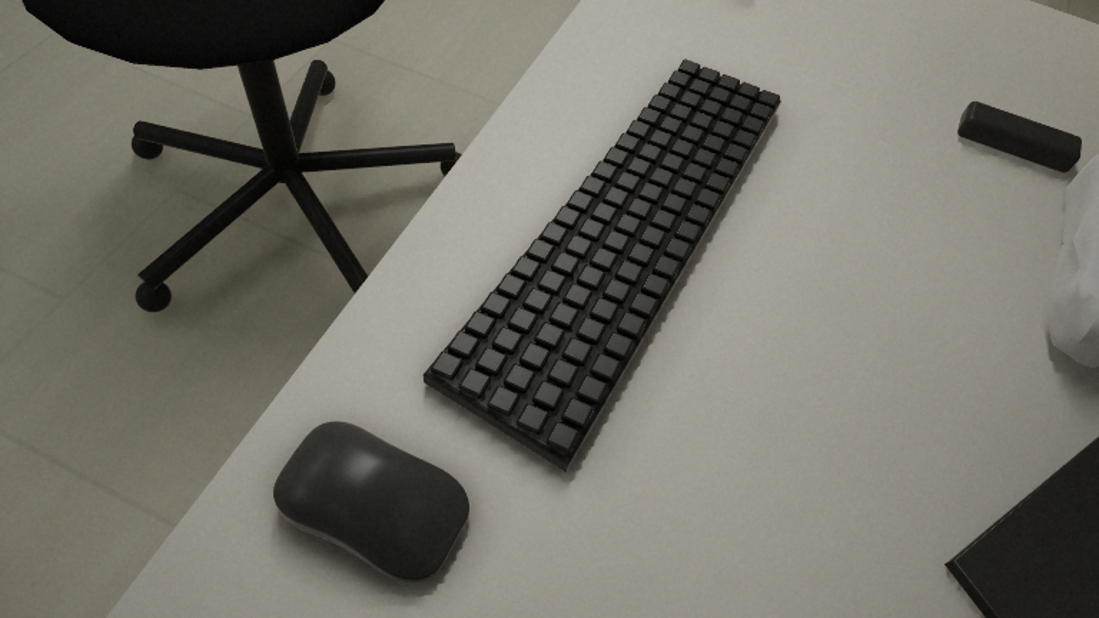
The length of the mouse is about 9.6 centimeters.
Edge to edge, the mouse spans 5.6 centimeters.
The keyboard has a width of 9.1 centimeters.
